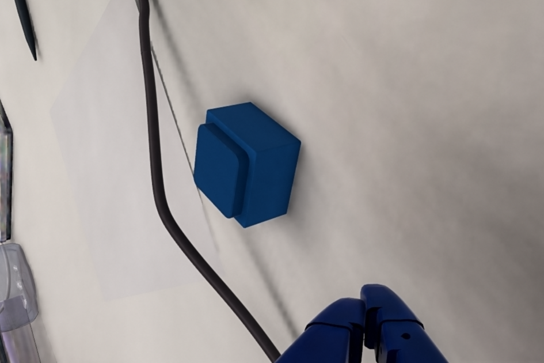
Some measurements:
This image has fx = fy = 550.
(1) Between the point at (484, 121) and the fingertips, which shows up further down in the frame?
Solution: The fingertips are further down in the frame.
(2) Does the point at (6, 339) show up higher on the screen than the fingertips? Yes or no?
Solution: No.
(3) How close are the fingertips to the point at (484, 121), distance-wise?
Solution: The point at (484, 121) is located 6.0 centimeters from the end effector's fingertips.
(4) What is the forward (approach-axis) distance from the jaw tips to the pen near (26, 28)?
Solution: Counting only the direction the gripper points, the pen near (26, 28) is ahead of the jaw tips by 32.0 centimeters.
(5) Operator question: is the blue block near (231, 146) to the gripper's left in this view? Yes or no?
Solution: yes
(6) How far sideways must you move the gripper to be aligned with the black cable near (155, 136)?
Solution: The left/right gap between the gripper fingers and the black cable near (155, 136) measures 5.7 centimeters left.
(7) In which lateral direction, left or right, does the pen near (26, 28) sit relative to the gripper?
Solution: Measured against the claw, the pen near (26, 28) lies left.
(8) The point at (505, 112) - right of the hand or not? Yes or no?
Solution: yes
